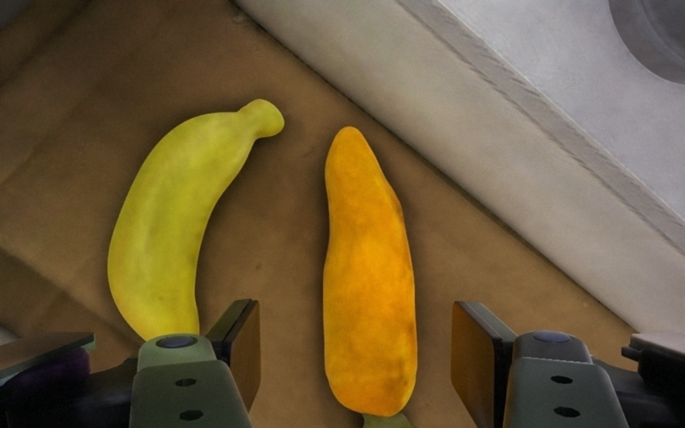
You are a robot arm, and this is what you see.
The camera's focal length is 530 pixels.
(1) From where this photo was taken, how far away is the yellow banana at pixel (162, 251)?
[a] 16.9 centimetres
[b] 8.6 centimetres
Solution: a
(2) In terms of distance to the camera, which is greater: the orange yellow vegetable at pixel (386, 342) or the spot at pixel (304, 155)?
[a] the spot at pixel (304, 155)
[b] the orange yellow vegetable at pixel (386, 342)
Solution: a
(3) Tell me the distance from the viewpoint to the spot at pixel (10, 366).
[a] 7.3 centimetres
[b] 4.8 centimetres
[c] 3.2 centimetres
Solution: a
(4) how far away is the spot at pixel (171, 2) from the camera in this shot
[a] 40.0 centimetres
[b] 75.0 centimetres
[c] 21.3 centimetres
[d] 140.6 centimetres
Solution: c
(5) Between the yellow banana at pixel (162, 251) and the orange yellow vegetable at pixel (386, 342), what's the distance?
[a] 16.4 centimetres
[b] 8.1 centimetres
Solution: b
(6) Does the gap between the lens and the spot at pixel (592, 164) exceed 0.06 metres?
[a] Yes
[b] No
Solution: a
